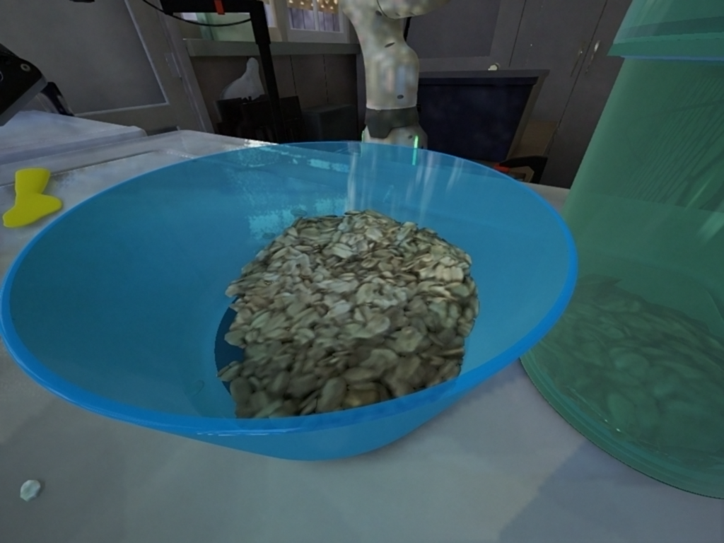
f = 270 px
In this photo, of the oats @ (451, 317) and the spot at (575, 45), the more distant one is the spot at (575, 45).
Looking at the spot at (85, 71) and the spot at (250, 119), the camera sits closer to the spot at (85, 71).
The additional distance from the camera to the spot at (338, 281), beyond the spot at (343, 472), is 1.4 in.
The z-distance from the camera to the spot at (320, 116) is 61.7 in.
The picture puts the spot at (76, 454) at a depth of 2.6 in.
